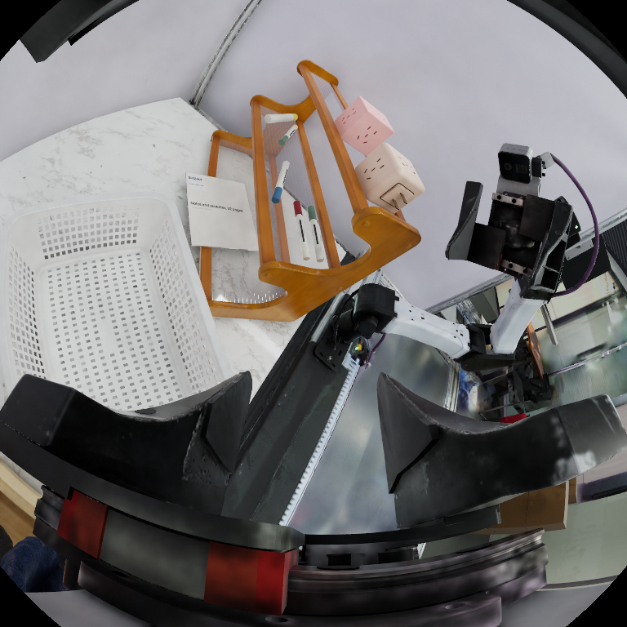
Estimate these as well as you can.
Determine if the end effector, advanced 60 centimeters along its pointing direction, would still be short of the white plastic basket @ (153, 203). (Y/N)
N
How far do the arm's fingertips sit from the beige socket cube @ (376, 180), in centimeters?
Approx. 24.4 centimeters
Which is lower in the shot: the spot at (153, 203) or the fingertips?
The fingertips
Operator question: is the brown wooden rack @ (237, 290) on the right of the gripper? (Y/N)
N
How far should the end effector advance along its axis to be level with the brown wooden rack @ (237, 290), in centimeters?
Approx. 28.3 centimeters
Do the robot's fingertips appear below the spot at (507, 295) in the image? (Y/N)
Y
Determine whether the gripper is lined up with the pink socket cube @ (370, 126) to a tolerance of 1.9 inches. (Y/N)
N
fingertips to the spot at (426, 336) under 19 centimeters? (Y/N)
N
